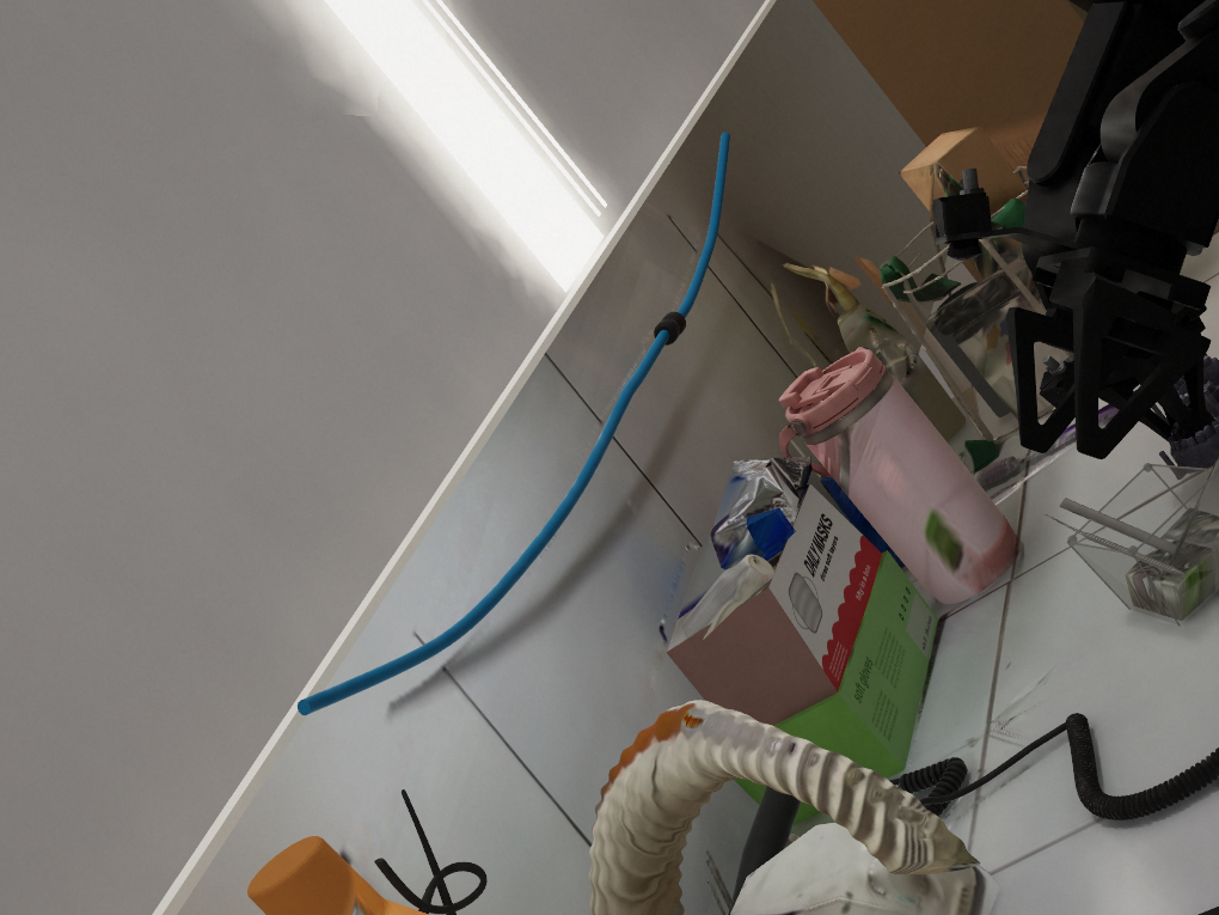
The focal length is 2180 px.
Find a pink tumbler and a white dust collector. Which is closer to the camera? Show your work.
Pink tumbler: pixel (962, 526), depth ≈ 179.9 cm
White dust collector: pixel (895, 829), depth ≈ 116.6 cm
Depths: 116.6 < 179.9
Answer: white dust collector
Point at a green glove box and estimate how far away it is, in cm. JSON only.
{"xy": [882, 662], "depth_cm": 170.7}
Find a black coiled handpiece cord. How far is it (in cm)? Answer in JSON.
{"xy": [1162, 801], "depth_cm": 133.9}
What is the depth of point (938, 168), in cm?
201.4
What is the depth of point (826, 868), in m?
1.404
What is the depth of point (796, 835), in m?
1.604
